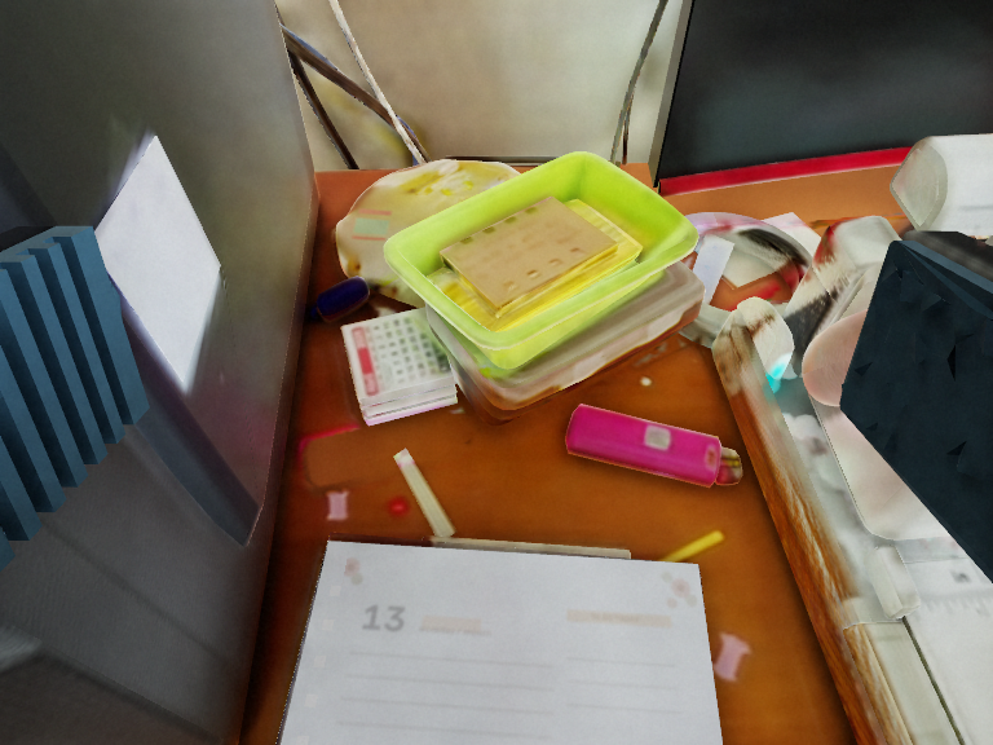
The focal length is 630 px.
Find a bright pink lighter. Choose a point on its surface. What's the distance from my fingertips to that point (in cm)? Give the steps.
Where the fingertips would meet: pixel (486, 325), depth ≈ 7.6 cm
Bright pink lighter: pixel (629, 449), depth ≈ 28.7 cm
Forward = object depth − fingertip depth = 28.7 − 7.6 = 21.1 cm
Right of the fingertips ≈ 6.2 cm
Down from the fingertips ≈ 4.1 cm
Total distance = √(forward² + right² + down²) = √(21.1² + 6.2² + 4.1²) = 22.4 cm
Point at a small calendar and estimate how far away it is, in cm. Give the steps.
Pixel: (402, 358)
Edges: (350, 366), (440, 344)
Span in the image = √((440 − 350)² + (366 − 344)²) = 93 px
Actual span ≈ 4.5 cm
Depth = focal length × actual span / span in the image = 630 × 4.5 / 93 = 30.5 cm
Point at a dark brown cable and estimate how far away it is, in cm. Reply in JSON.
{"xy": [310, 96], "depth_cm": 41.7}
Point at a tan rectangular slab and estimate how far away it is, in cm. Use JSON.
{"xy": [565, 250], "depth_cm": 28.9}
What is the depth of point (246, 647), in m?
0.239
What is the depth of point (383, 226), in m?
0.386
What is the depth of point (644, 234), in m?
0.299
